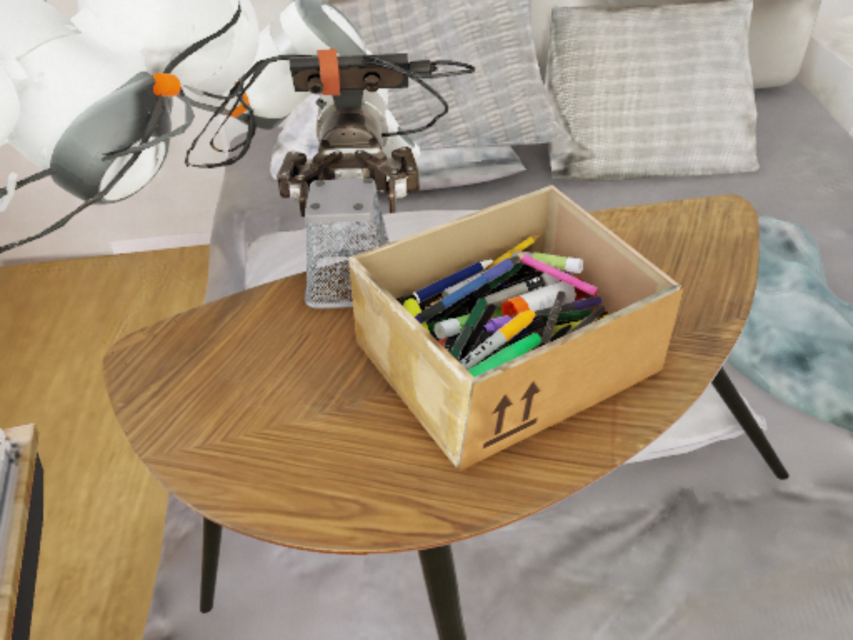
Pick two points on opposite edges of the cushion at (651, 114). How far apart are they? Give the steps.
True size ≈ 43.7 cm
Opposite edges: (647, 5), (654, 176)
Apparent size = √((654 - 647)² + (176 - 5)²) = 171 px
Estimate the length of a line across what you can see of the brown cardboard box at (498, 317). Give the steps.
True size ≈ 26.4 cm
Opposite edges: (383, 375), (634, 249)
Apparent size = √((634 - 383)² + (375 - 249)²) = 281 px
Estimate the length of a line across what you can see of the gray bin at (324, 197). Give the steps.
True size ≈ 13.7 cm
Opposite edges: (347, 178), (347, 308)
Apparent size = 308 - 178 = 130 px
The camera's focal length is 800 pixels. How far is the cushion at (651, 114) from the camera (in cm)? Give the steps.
Depth = focal length · true size / apparent size = 800 · 43.7 / 171 = 204.4 cm
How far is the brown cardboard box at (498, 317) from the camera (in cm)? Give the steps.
Depth = focal length · true size / apparent size = 800 · 26.4 / 281 = 75.2 cm
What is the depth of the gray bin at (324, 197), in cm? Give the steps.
Depth = focal length · true size / apparent size = 800 · 13.7 / 130 = 84.3 cm
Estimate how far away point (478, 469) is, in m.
0.69
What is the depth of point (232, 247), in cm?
186.6
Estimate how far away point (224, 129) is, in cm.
247.7
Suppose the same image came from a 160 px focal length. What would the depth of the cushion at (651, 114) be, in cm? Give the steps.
Depth = focal length · true size / apparent size = 160 · 43.7 / 171 = 40.9 cm
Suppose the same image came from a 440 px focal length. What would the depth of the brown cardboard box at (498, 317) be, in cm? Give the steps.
Depth = focal length · true size / apparent size = 440 · 26.4 / 281 = 41.3 cm
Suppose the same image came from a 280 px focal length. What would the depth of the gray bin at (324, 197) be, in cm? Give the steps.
Depth = focal length · true size / apparent size = 280 · 13.7 / 130 = 29.5 cm
